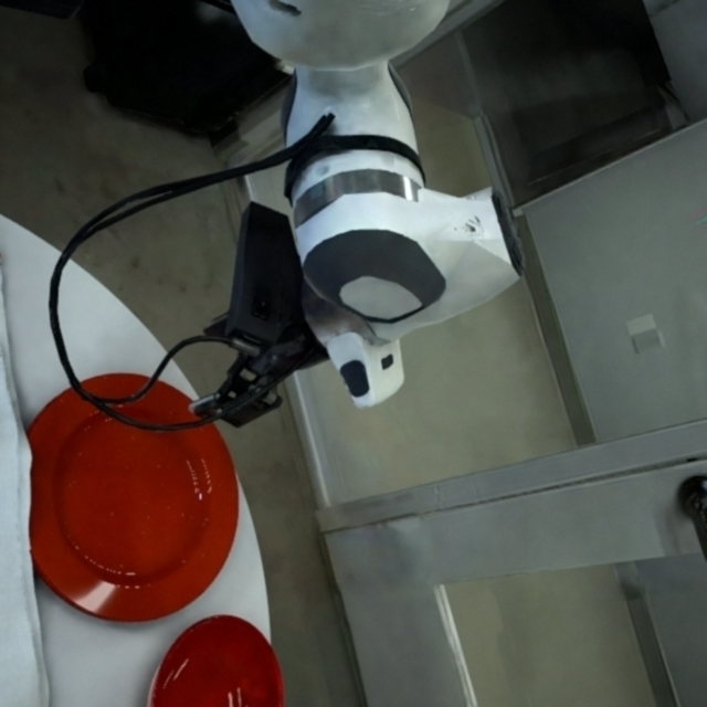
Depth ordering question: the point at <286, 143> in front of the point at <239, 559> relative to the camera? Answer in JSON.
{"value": true}
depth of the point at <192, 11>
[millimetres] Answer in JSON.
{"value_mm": 1584}
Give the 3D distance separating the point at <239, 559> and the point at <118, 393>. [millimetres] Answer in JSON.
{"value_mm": 247}
